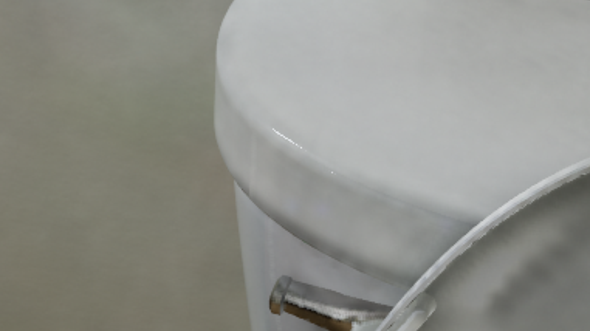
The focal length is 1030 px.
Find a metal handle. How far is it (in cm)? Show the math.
Pixel: (332, 303)
Edges: (323, 328), (334, 291)
Size in the image = √((334 − 323)² + (328 − 291)²) = 39 px
Physical size ≈ 1.6 cm
Depth = focal length × physical size / size in the image = 1030 × 1.6 / 39 = 42.3 cm
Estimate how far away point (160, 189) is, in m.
0.687
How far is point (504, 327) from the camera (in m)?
0.381
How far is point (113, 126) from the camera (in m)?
0.658
